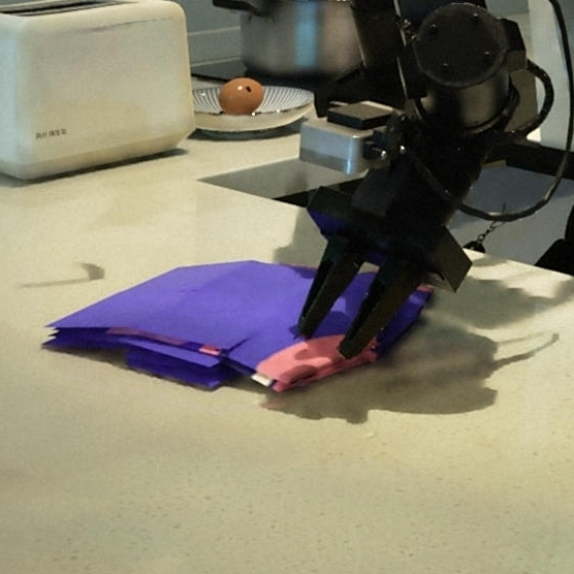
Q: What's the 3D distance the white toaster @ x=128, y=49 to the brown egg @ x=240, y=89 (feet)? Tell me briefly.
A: Somewhere around 0.8 feet.
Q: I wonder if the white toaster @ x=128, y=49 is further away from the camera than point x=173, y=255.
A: Yes
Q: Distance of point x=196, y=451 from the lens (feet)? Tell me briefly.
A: Maybe 2.8 feet.
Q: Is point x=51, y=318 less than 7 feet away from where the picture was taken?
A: Yes
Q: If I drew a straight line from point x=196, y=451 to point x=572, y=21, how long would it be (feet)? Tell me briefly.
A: Estimated: 1.8 feet.
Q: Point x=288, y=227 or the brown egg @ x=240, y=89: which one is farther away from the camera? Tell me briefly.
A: Farther: the brown egg @ x=240, y=89
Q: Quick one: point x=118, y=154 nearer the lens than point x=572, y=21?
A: No
